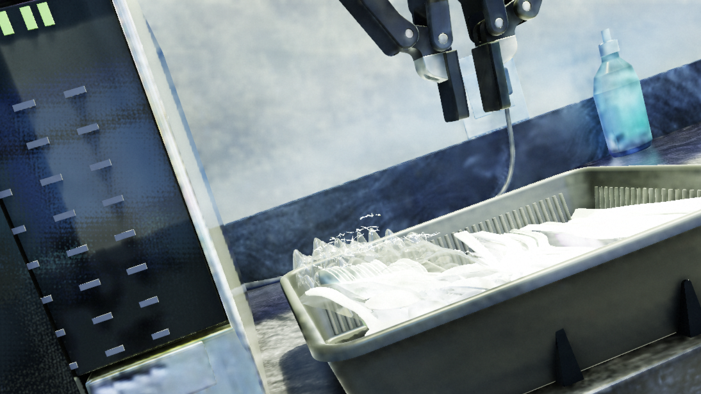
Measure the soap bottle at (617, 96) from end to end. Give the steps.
Physical size: about 19.8 cm
Edge pixels: (601, 30), (632, 153)
Size in the image = sqrt((632 - 601)^2 + (153 - 30)^2) = 127 px
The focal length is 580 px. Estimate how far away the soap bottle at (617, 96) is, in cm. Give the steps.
Distance from the camera = focal length * physical size / size in the image = 580 * 19.8 / 127 = 90.4 cm
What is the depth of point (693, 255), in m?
0.325
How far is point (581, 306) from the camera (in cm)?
31.8
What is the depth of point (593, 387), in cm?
31.7
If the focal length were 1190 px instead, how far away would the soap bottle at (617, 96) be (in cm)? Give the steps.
Distance from the camera = focal length * physical size / size in the image = 1190 * 19.8 / 127 = 185.5 cm
